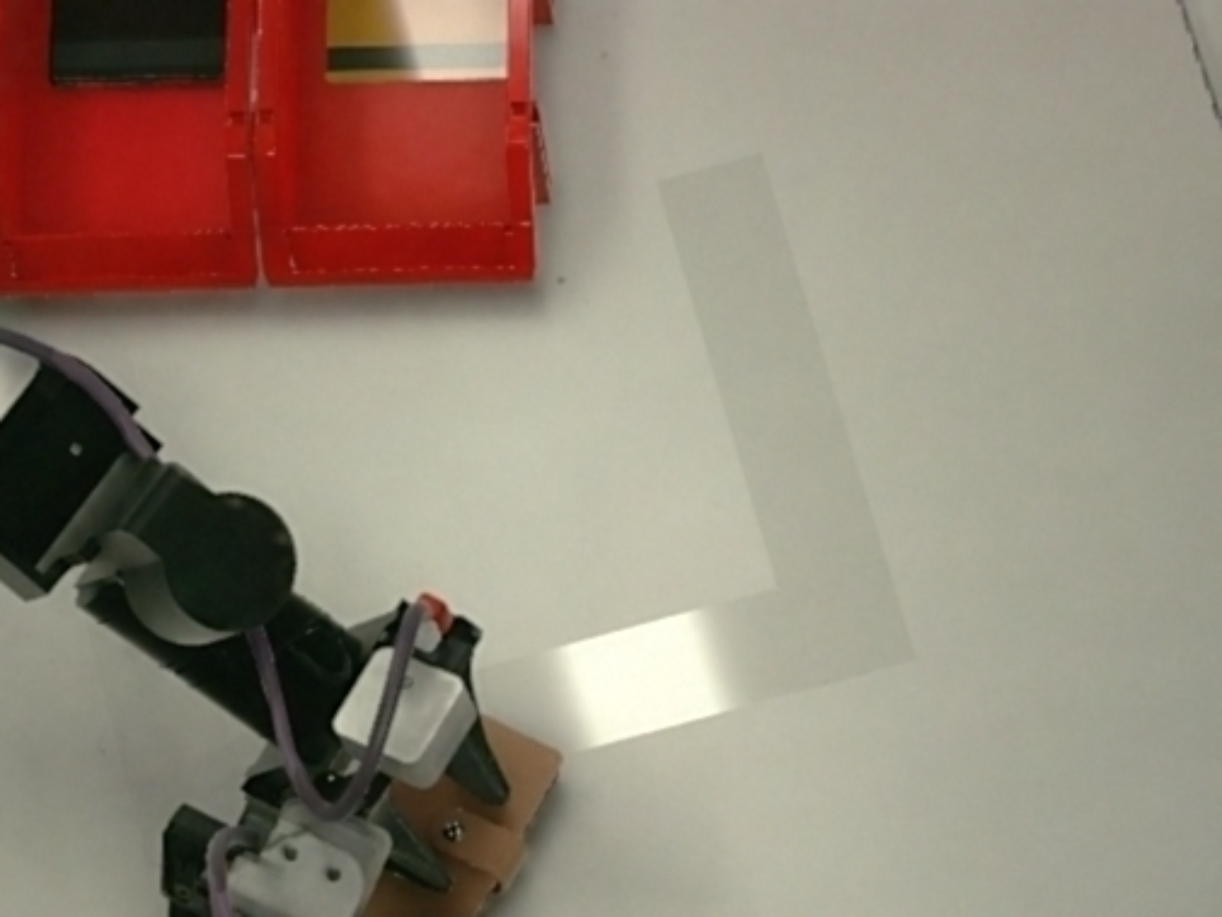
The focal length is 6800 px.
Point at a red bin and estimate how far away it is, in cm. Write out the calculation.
Pixel: (318, 172)
Opposite edges: (254, 143), (546, 143)
Span in pixels = 546 - 254 = 292 px
Real span ~ 12.7 cm
Depth = focal length * real span / span in pixels = 6800 * 12.7 / 292 = 295.8 cm
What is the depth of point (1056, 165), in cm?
296.8
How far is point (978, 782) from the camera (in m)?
2.87
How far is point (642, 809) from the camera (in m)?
2.88
